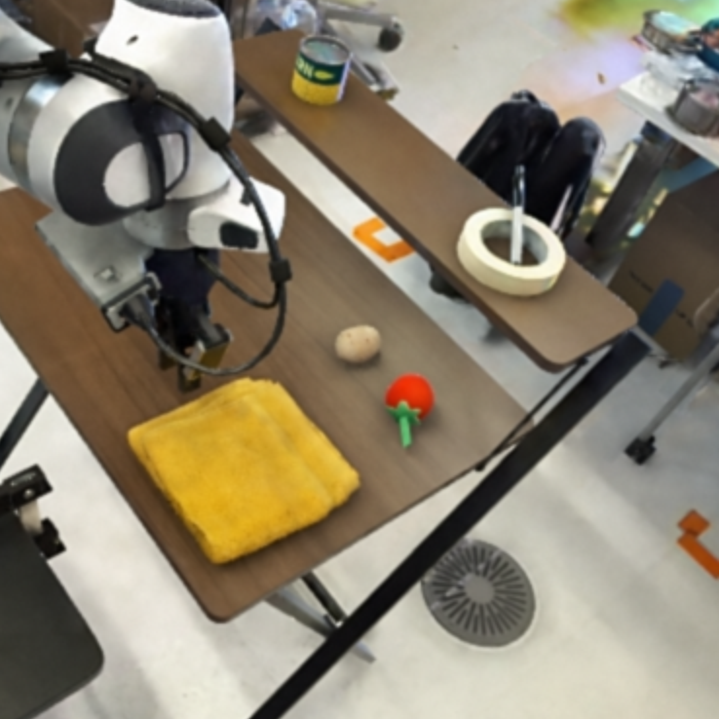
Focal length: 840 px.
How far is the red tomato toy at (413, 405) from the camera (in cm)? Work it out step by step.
Real size ~ 5.0 cm
Edge pixels: (391, 416), (434, 397)
Apparent size = sqrt((434 - 391)**2 + (416 - 397)**2) = 47 px
Distance = focal length * real size / apparent size = 840 * 5.0 / 47 = 89.4 cm
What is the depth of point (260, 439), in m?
0.86
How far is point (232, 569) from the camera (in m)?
0.79
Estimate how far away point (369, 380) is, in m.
0.96
